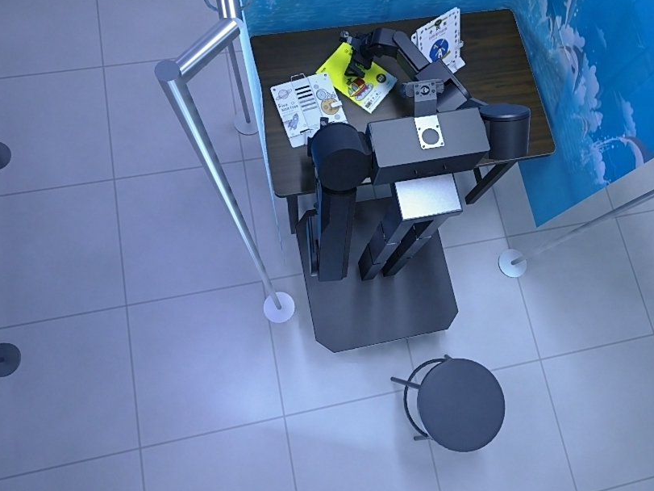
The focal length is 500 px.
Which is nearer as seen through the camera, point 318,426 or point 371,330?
point 371,330

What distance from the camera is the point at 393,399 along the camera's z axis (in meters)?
2.198

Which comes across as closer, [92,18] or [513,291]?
[513,291]

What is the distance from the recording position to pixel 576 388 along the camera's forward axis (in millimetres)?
2237

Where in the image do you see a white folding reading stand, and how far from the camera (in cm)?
(302, 119), 167.8 cm

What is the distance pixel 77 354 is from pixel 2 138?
1.087 m

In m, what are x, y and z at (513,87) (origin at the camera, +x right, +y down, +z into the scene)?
(0.676, -0.572, 1.751)

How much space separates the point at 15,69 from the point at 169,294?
135.9cm

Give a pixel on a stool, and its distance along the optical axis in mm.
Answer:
(466, 392), 1763 mm

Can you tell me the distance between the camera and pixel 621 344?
2293 millimetres

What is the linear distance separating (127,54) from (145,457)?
1896 mm

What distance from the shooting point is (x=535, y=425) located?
2193mm

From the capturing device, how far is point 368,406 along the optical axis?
2187 mm

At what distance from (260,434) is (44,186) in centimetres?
149.5

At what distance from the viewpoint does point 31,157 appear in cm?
239.1

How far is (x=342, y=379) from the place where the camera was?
2210 mm

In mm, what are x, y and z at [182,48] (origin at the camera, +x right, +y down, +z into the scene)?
(-731, -1003, 2559)

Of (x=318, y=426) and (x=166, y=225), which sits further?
(x=166, y=225)

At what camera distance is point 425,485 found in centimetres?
212.0
